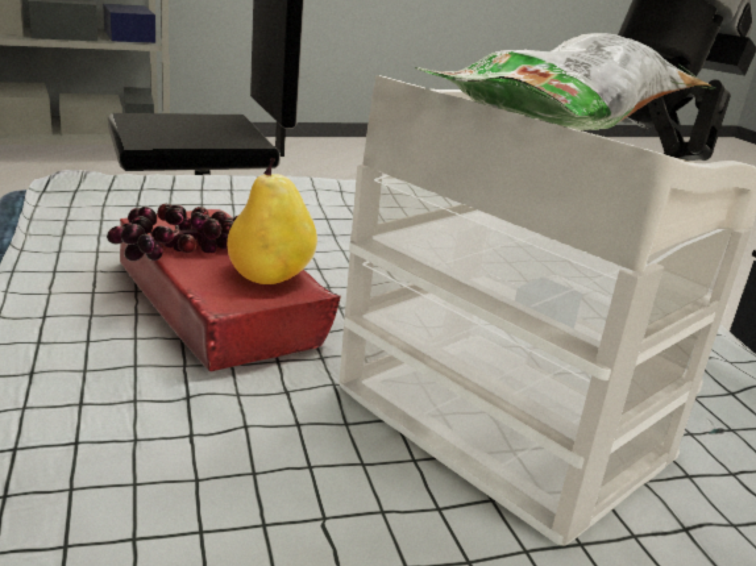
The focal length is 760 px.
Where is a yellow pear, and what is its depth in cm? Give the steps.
Position in the image: (258, 233)
Opposite edges: (252, 281), (297, 190)
Size in pixels = sqrt((297 - 252)^2 + (281 - 190)^2) = 102 px
Real size ≈ 8.6 cm
Depth = focal length * real size / size in pixels = 760 * 8.6 / 102 = 64.1 cm
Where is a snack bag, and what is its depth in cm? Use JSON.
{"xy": [617, 87], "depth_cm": 45.1}
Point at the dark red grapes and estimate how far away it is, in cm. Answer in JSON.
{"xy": [133, 232], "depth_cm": 65.5}
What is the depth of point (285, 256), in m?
0.63
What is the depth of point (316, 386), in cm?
60.3
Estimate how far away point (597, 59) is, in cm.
46.3
